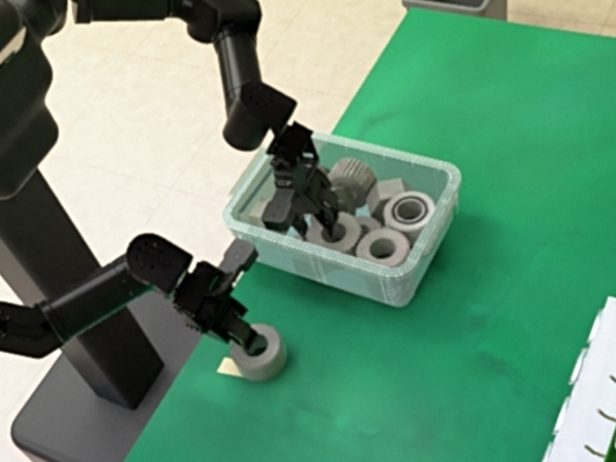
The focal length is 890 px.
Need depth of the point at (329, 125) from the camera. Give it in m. 3.27
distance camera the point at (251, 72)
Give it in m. 1.59
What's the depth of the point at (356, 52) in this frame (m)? 3.49
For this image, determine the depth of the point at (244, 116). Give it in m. 1.52
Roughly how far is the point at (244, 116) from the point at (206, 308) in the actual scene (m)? 0.34
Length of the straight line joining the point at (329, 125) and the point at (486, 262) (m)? 1.63
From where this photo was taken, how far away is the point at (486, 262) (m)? 1.73
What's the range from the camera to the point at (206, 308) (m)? 1.56
